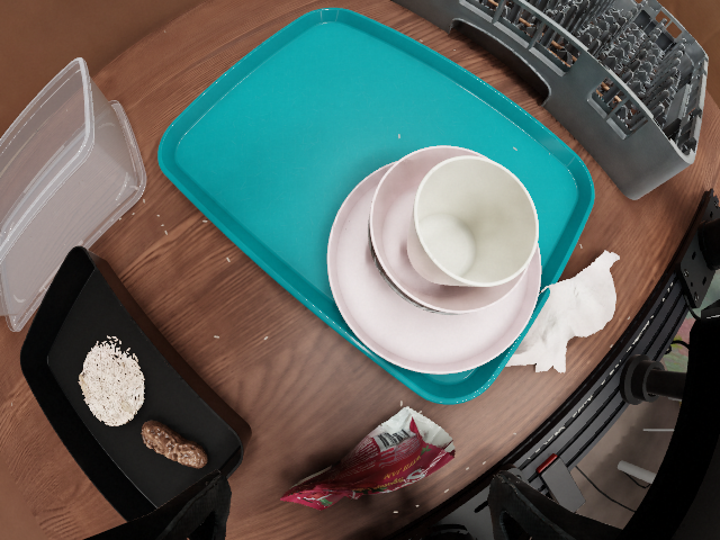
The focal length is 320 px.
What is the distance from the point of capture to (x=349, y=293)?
0.266m

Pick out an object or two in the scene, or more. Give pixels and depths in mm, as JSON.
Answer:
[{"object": "cream cup", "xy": [478, 243], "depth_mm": 239}, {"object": "brown food waste", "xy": [153, 439], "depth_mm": 233}, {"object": "white rice", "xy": [99, 379], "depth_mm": 247}, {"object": "red snack wrapper", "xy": [398, 452], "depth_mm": 235}, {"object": "white crumpled napkin", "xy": [584, 313], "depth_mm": 247}, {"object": "grey dishwasher rack", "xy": [590, 118], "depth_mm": 269}]

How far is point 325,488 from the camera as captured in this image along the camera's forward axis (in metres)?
0.215

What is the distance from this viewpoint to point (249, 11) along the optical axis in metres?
0.345

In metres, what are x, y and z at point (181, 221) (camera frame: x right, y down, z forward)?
(-0.179, -0.049, 0.287)

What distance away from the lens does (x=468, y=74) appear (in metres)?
0.299

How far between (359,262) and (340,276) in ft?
0.066

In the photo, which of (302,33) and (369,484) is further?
(302,33)

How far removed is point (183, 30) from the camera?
34.2 centimetres

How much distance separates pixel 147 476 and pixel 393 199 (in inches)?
14.40

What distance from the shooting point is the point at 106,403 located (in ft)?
0.777

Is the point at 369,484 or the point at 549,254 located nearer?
the point at 369,484

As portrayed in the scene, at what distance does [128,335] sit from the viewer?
26.3 cm

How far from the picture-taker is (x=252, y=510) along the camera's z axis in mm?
238

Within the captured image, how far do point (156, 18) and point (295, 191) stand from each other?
1.393 feet

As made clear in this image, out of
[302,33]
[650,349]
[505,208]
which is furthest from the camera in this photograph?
[302,33]

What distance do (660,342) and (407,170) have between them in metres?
0.345

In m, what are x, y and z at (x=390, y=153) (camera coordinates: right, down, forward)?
(0.030, -0.111, 0.294)
